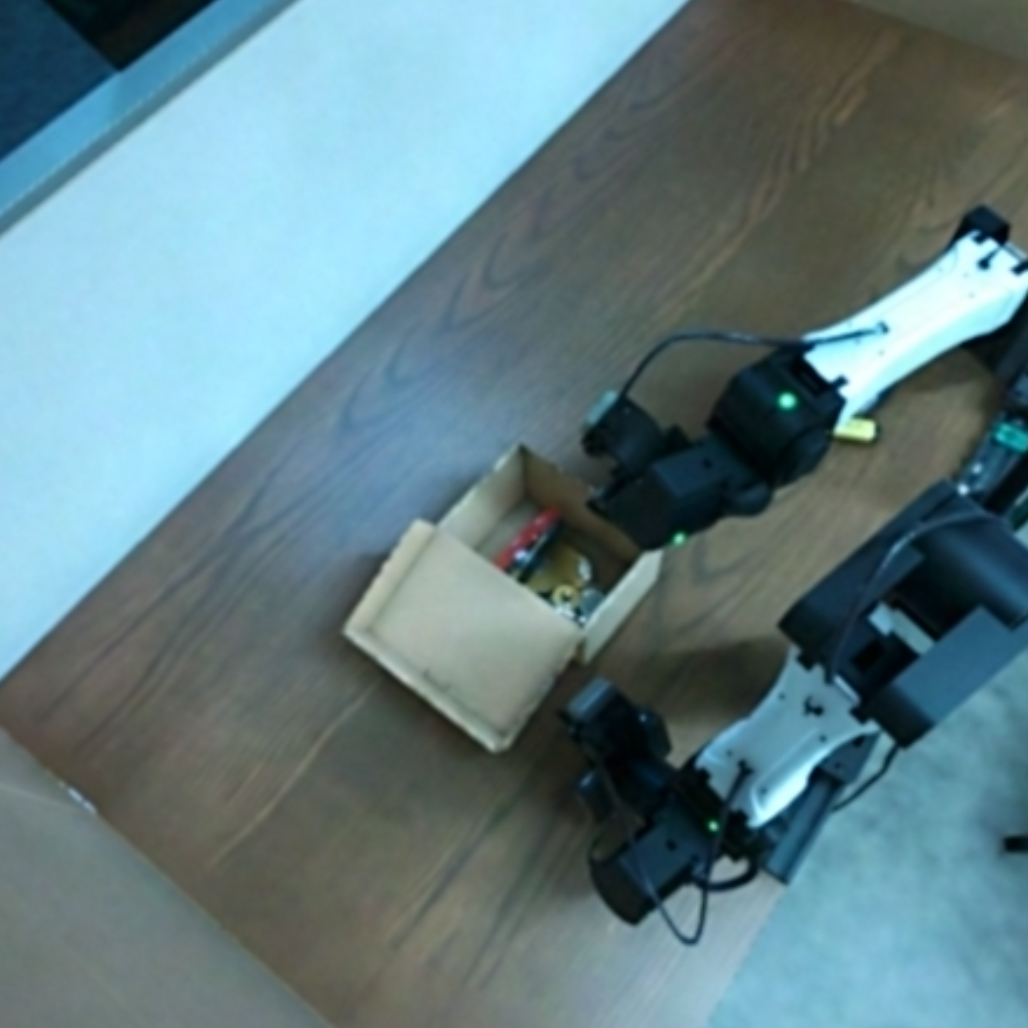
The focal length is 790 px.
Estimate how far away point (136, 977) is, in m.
0.512
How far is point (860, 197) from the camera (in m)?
1.104
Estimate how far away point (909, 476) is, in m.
0.920
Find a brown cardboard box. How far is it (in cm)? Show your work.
Location: (464, 670)
Opposite edges: (418, 692), (587, 486)
Size in the image = sqrt((587 - 418)^2 + (692 - 486)^2) = 266 px
Real size: about 28.4 cm
Depth = focal length * real size / size in the image = 790 * 28.4 / 266 = 84.3 cm
